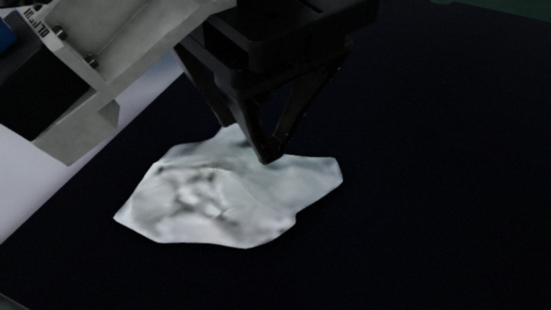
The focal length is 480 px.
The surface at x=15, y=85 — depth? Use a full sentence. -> Relative to the camera, the surface at x=15, y=85 sits at a depth of 153 millimeters.
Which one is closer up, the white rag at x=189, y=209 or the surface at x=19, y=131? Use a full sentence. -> The white rag at x=189, y=209 and the surface at x=19, y=131 differ in depth, and the closer of them is the surface at x=19, y=131.
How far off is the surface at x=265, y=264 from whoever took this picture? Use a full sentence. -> The distance from the camera to the surface at x=265, y=264 is 315 millimeters.
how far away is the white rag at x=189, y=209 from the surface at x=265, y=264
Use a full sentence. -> As the crow flies, the surface at x=265, y=264 to the white rag at x=189, y=209 is 67 millimeters.
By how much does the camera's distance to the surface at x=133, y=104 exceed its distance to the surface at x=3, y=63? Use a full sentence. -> The depth of the surface at x=133, y=104 minus the depth of the surface at x=3, y=63 comes out to 283 millimeters.
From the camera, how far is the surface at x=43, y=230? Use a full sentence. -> From the lens, the surface at x=43, y=230 is about 333 millimeters away.
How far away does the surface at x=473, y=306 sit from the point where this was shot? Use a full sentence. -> The camera is separated from the surface at x=473, y=306 by 295 millimeters.
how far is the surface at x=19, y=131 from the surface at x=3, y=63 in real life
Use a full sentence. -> The 3D distance between the surface at x=3, y=63 and the surface at x=19, y=131 comes to 23 millimeters.
